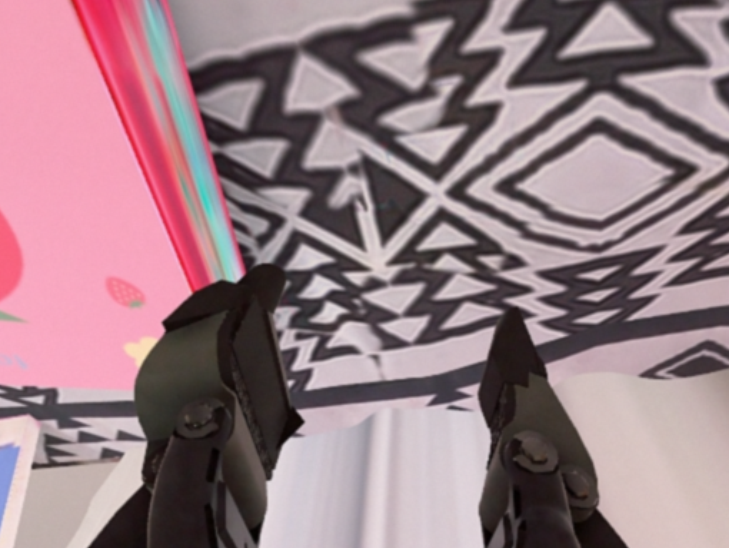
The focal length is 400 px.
Along the approach vector, what's the offset from the TCP to pixel x=39, y=384? Report lengths in m.
=> 0.049
How far forward, along the gripper's axis, is pixel x=147, y=125 from the tips of the jaws? Report lengths in m.
=> 0.068
Would you say pixel x=147, y=125 is left or right of the gripper?
=> left
